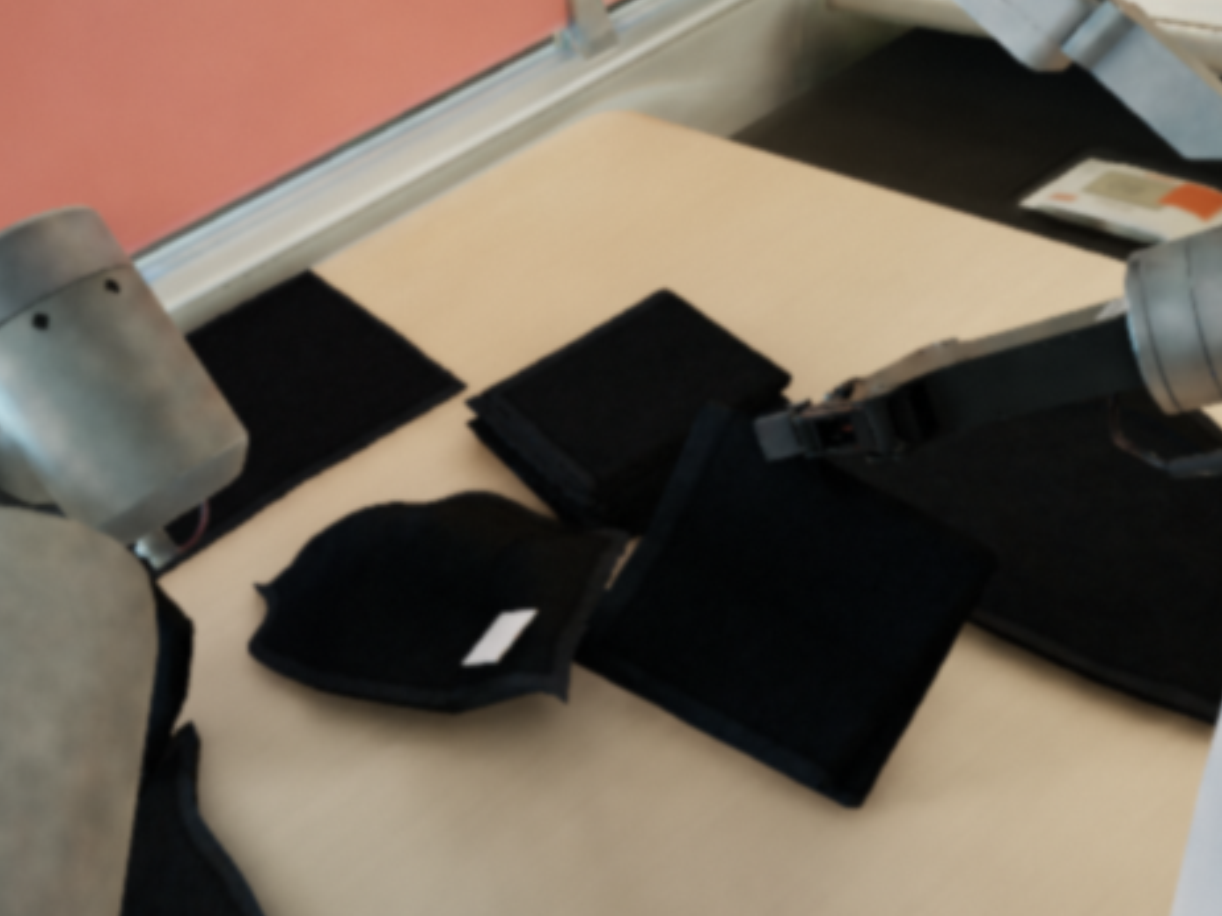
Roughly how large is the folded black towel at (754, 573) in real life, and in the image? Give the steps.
True span: about 15.1 cm
Endpoints: (652, 518), (937, 673)
Apparent span = sqrt((937 - 652)^2 + (673 - 518)^2) = 324 px
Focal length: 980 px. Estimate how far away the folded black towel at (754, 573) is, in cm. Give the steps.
Distance from the camera = focal length * true span / apparent span = 980 * 15.1 / 324 = 45.7 cm
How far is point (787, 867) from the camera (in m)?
0.455
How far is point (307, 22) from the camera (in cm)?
93.5
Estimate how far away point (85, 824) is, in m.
0.210
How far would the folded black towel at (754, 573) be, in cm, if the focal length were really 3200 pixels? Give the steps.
Distance from the camera = focal length * true span / apparent span = 3200 * 15.1 / 324 = 149.1 cm
